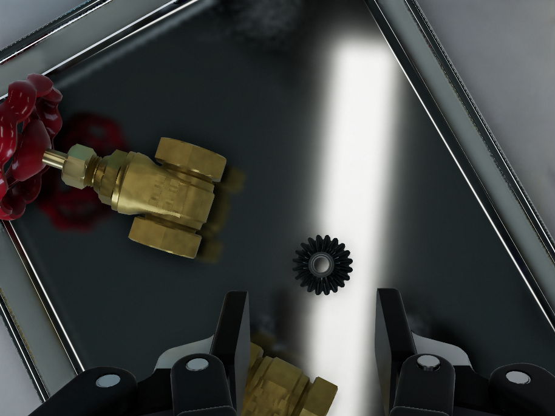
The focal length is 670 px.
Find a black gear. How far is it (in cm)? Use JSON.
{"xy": [326, 279], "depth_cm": 23.0}
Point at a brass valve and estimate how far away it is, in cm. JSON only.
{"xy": [127, 183], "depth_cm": 22.0}
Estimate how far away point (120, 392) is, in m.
0.140
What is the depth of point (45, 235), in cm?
24.9
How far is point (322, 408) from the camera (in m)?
0.213
